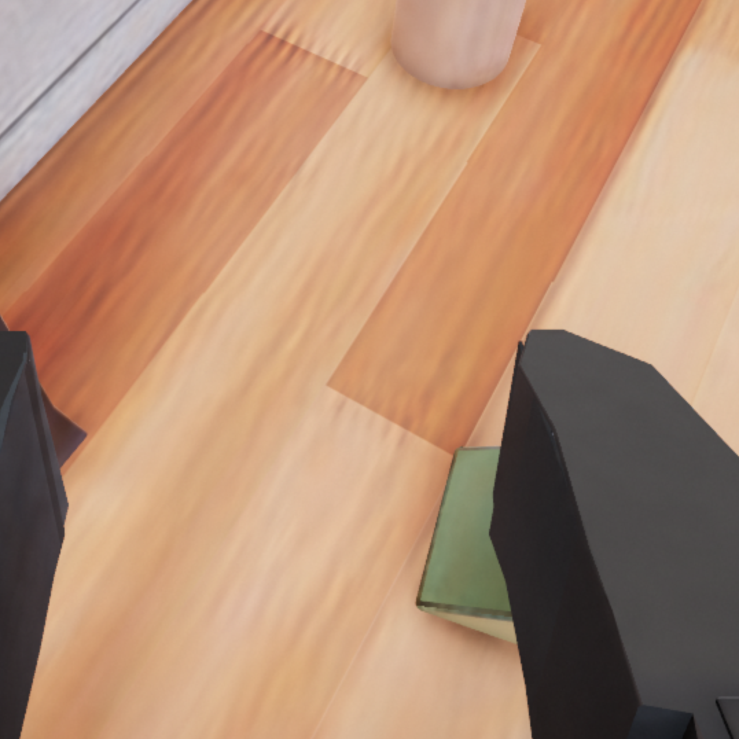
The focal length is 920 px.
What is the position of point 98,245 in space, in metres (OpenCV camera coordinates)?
(-0.056, -0.025, 0.183)

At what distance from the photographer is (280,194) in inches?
7.58

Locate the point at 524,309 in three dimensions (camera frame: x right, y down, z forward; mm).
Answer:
(30, -12, 186)

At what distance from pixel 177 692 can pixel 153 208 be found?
9.4 cm

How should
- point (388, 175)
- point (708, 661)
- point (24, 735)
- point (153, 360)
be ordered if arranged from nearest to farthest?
point (708, 661)
point (24, 735)
point (153, 360)
point (388, 175)

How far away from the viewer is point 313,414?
6.76 inches

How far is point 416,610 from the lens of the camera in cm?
15.8

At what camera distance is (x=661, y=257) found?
0.194 meters

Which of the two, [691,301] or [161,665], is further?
[691,301]

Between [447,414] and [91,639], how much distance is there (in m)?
0.073

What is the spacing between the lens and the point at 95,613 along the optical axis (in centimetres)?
15.3

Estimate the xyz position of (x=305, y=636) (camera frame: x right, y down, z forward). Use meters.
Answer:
(-0.011, 0.043, 0.155)

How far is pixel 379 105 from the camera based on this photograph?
20.6cm

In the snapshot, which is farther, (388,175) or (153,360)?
(388,175)

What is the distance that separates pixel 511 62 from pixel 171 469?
0.125 m

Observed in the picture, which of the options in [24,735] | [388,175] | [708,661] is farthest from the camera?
[388,175]

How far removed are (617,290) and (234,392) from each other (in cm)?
8.0

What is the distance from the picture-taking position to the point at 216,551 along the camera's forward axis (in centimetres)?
15.9

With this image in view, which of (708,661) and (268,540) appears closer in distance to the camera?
(708,661)

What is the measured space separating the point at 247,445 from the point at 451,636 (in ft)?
0.154

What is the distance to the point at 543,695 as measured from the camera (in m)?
0.076

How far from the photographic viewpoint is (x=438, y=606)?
0.155 meters

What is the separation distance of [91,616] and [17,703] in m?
0.083
